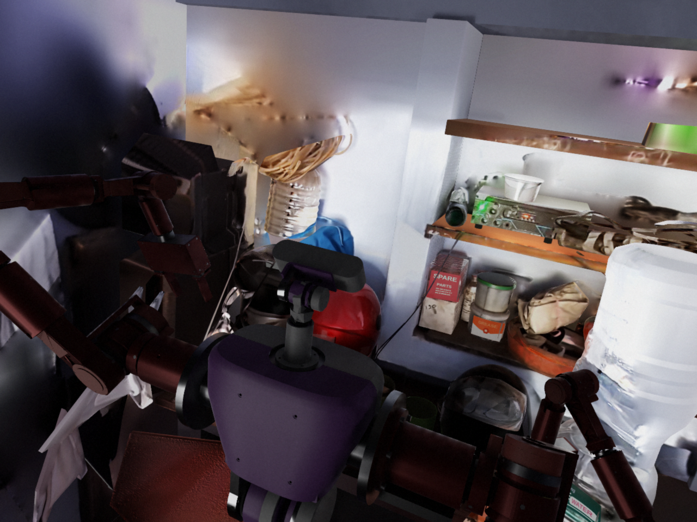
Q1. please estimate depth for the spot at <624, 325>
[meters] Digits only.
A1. 1.011

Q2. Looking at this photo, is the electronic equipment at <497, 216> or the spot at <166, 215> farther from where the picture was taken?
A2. electronic equipment at <497, 216>

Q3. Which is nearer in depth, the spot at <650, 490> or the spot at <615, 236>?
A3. spot at <650, 490>

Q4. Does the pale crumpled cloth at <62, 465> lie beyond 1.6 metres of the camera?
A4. No.

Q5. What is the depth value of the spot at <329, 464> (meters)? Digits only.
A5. 0.754

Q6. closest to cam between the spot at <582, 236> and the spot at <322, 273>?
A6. spot at <322, 273>

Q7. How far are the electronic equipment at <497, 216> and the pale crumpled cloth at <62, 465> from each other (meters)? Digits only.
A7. 1.285

